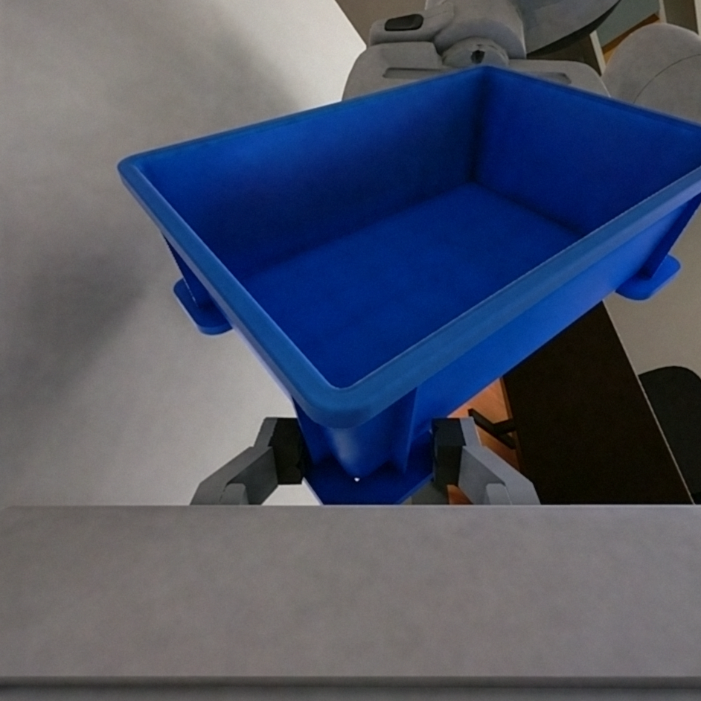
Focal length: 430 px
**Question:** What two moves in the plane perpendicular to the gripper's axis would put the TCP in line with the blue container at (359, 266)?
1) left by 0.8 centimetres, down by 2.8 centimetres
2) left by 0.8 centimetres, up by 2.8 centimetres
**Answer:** 2)

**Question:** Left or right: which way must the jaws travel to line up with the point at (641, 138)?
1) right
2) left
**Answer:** 1)

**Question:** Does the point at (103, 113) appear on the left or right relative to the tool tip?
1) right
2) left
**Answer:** 2)

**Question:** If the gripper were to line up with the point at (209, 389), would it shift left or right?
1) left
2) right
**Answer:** 1)

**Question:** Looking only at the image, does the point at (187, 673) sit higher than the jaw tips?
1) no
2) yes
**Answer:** 1)

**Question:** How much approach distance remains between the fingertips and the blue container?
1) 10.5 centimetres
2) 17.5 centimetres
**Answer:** 1)

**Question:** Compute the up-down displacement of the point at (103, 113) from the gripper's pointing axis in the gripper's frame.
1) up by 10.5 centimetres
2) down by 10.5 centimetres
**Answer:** 1)

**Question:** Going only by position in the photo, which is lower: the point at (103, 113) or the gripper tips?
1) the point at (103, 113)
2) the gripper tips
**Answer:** 2)

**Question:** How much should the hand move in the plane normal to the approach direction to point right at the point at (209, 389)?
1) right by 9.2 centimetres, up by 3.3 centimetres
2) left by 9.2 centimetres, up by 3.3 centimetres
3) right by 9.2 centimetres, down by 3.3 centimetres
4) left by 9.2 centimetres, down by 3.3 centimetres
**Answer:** 4)

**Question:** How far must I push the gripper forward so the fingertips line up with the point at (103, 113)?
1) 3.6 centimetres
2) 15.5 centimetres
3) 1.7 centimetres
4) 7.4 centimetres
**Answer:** 2)

